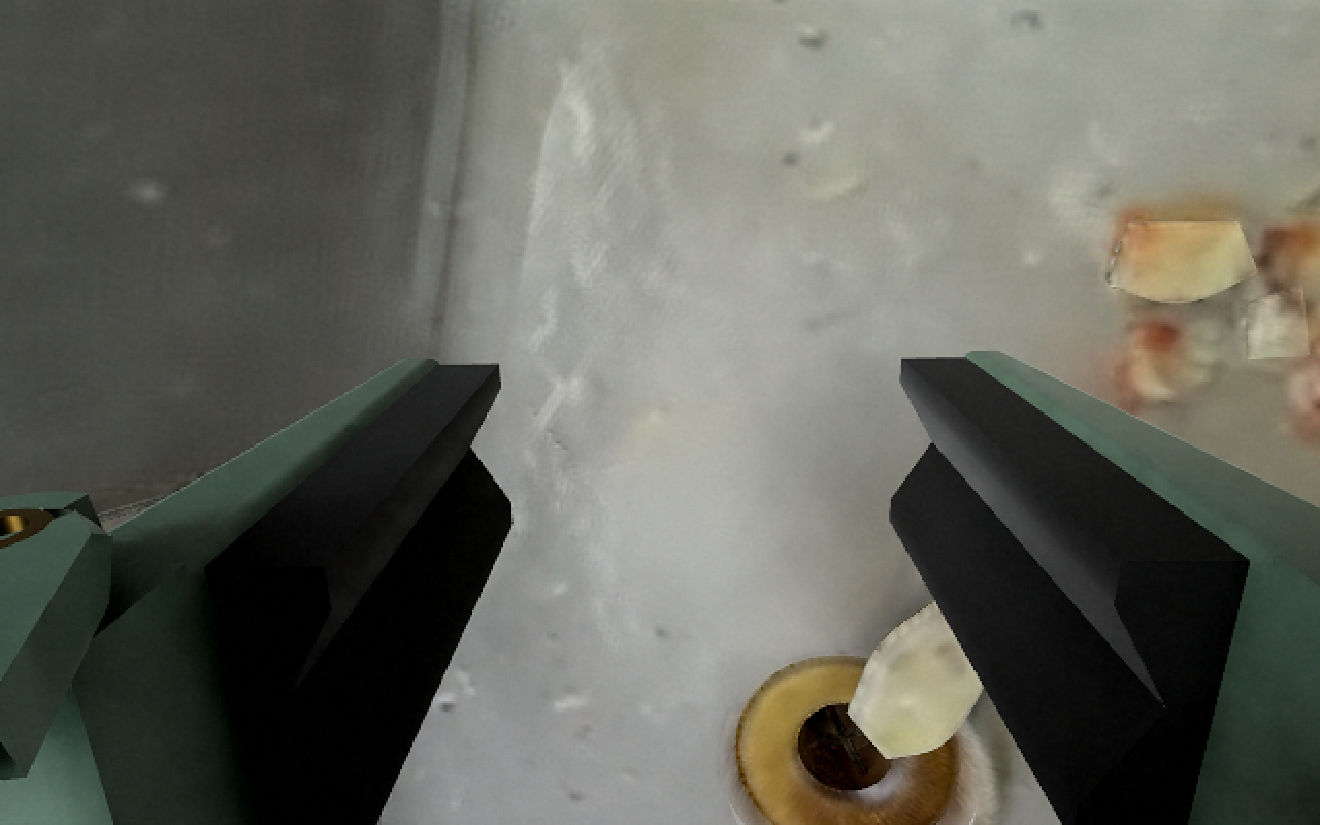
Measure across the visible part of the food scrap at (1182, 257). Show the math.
True size ~ 1.7 cm
Opposite edges: (1182, 221), (1182, 303)
Size in the image = 303 - 221 = 82 px
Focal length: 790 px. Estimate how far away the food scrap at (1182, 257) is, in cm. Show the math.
Depth = focal length * true size / size in the image = 790 * 1.7 / 82 = 16.4 cm
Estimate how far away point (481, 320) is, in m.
0.195
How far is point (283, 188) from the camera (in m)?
0.158
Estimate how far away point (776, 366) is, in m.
0.185
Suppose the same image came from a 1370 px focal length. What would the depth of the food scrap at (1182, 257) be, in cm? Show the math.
Depth = focal length * true size / size in the image = 1370 * 1.7 / 82 = 28.4 cm
